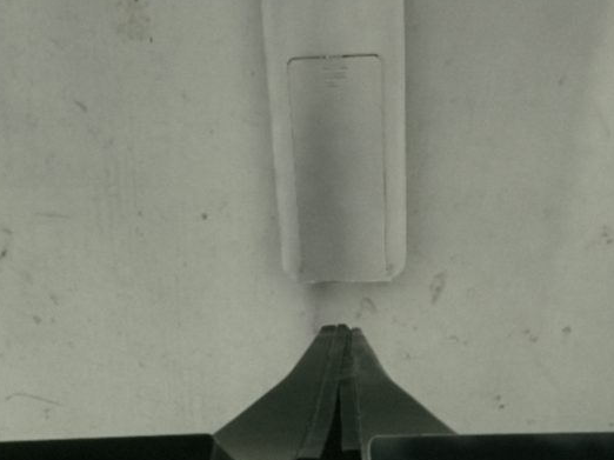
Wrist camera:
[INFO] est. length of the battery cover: 6.1 cm.
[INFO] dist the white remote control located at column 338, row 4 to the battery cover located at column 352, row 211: 5.2 cm.
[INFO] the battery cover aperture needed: 2.4 cm.
